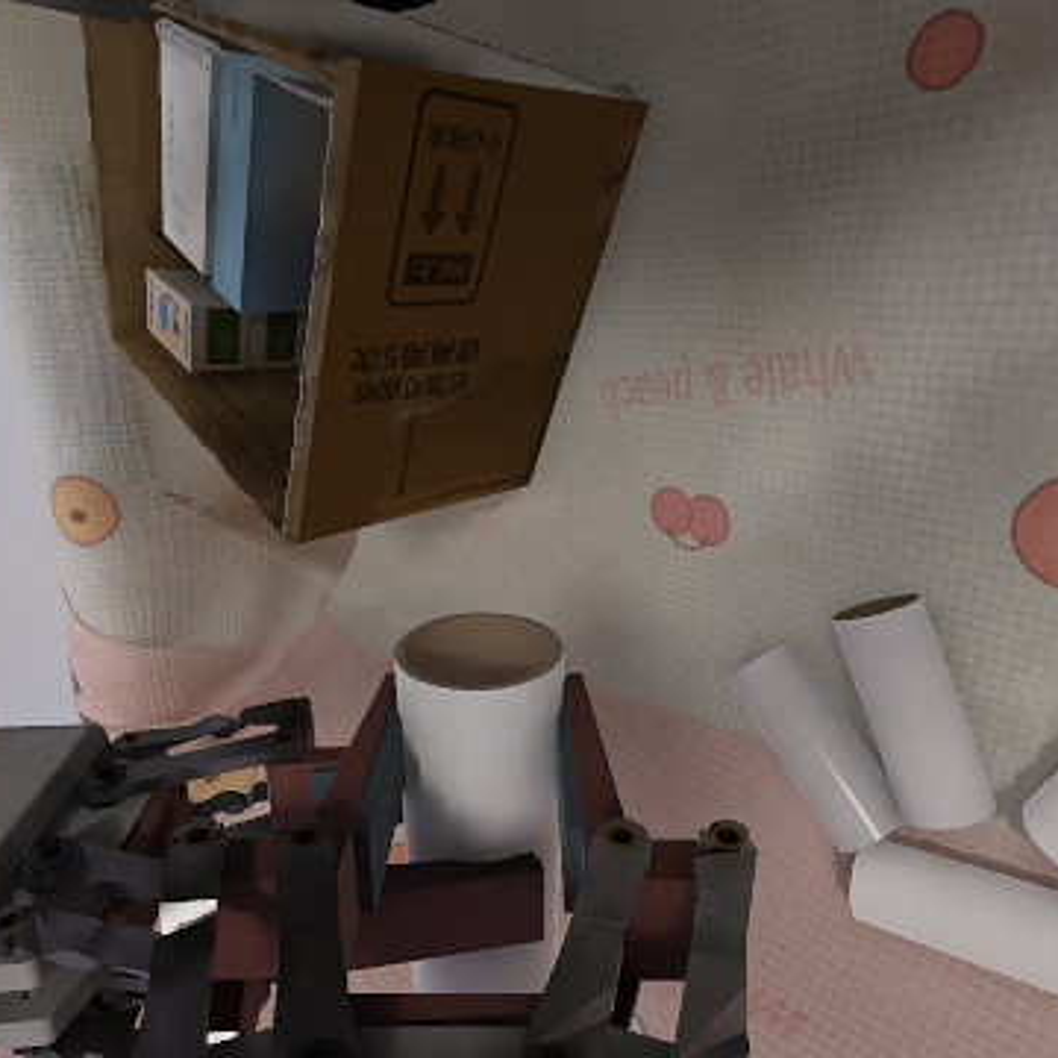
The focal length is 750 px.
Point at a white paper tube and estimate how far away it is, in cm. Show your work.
Pixel: (971, 900)
Edges: (976, 963), (1008, 876)
Span in pixels = √((1008 − 976)² + (963 − 876)²) = 93 px
True span ≈ 4.0 cm
Depth = focal length × true span ÷ span in pixels = 750 × 4.0 ÷ 93 = 32.3 cm
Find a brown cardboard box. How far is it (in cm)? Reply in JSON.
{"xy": [430, 160], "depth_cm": 33.9}
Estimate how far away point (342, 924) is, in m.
0.132
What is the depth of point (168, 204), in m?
0.542
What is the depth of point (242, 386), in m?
0.552
